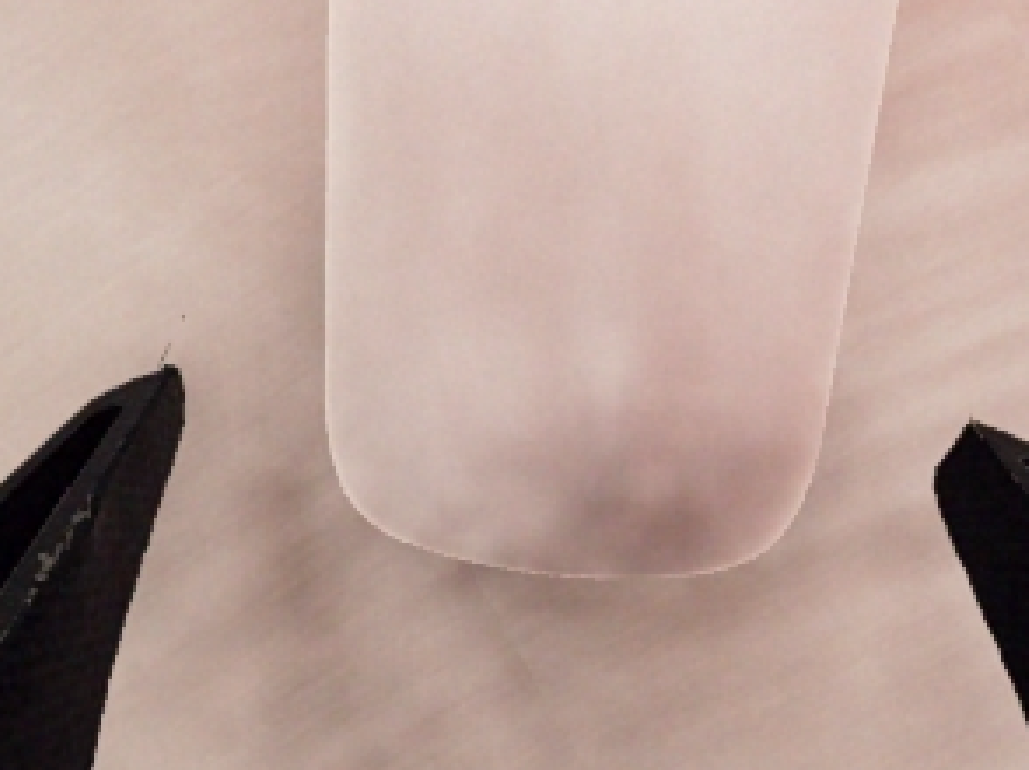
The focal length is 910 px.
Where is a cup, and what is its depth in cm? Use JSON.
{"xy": [516, 155], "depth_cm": 9.2}
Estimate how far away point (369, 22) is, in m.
0.101
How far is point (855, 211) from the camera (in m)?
0.108
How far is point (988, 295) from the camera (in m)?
0.163
